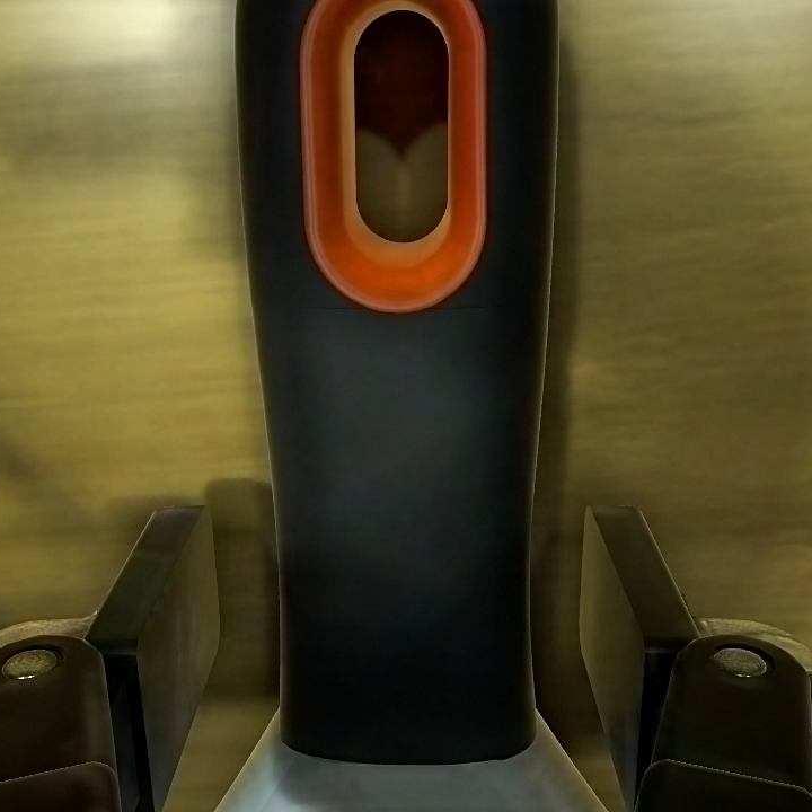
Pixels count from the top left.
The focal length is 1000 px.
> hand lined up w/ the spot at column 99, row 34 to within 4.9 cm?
no
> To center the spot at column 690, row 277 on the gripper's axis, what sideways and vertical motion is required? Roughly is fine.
4 cm to the right, 4 cm up
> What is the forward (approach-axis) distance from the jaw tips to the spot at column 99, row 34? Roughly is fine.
1 cm
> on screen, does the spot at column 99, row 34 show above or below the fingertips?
above
